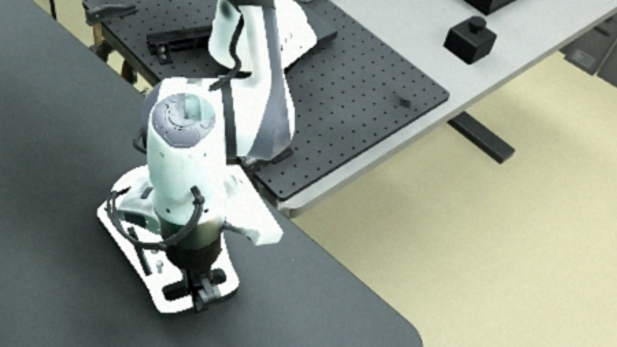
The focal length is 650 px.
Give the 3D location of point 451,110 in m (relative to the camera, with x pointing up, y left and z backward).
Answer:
(0.129, -0.293, -1.340)

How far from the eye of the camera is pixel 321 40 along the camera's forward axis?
4.422ft

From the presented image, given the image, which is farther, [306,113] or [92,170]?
[306,113]

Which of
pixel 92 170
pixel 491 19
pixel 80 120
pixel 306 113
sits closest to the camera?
pixel 92 170

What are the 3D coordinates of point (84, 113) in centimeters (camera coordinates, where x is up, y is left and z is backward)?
(10.9, 40.6, -117.0)

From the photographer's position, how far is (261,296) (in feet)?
3.213

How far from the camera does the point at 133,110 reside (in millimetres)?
1192

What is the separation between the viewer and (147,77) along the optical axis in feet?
4.232

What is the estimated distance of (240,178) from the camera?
0.865 meters

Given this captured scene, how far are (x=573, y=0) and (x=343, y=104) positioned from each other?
78.7 centimetres

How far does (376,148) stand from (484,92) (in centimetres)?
32.8

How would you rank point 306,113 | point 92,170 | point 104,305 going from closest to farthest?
point 104,305 < point 92,170 < point 306,113

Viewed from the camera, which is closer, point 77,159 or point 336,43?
point 77,159

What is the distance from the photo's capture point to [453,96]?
53.88 inches

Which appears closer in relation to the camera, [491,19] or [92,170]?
[92,170]

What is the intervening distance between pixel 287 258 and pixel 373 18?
27.72 inches

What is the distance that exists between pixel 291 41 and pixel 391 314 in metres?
0.580

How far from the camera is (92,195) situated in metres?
1.055

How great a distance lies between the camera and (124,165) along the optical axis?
43.53 inches

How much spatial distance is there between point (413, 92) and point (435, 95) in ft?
0.152

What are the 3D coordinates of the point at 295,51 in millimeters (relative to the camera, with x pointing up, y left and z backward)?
(241, 26, -1289)

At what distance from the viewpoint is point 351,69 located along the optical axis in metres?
1.356

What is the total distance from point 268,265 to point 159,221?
0.291 m
